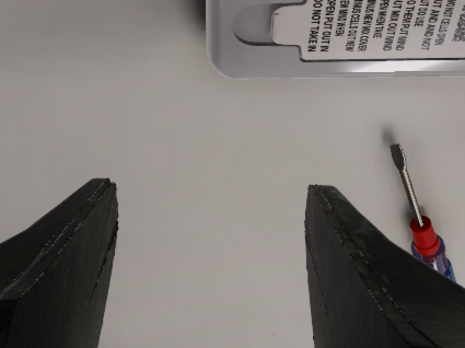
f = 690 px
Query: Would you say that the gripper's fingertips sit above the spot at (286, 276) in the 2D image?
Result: Yep.
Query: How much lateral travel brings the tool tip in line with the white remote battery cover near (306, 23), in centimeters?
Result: Right: 2.3 cm.
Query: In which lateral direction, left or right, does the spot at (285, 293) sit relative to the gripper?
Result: Right.
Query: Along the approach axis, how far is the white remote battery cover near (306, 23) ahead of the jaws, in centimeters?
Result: 5.6 cm.
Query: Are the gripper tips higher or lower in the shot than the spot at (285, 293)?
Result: Higher.
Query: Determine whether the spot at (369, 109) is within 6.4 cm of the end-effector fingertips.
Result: Nope.
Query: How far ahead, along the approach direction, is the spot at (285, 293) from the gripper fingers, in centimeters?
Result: 5.5 cm.
